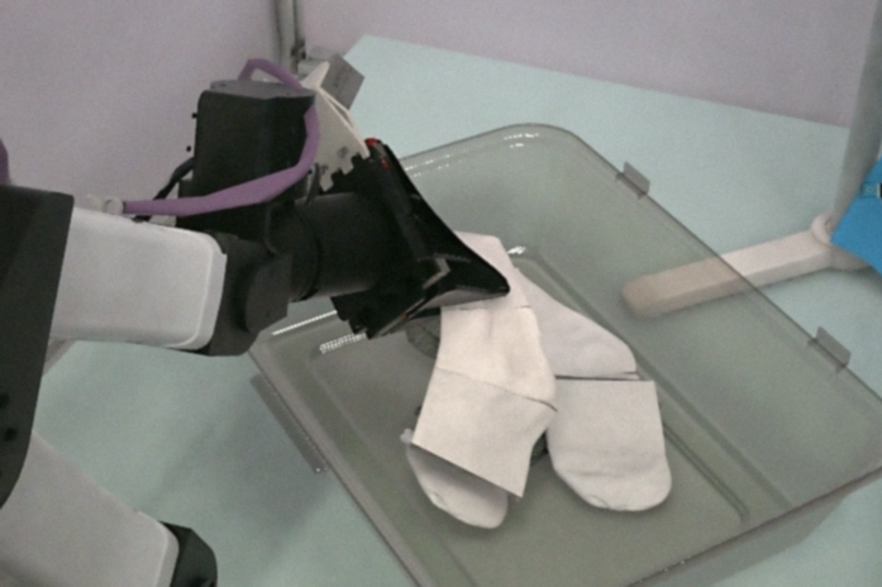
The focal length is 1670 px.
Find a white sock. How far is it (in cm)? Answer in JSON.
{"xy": [495, 395], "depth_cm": 100.3}
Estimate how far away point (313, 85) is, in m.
0.960
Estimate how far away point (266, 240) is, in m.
0.857
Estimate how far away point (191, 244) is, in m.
0.766
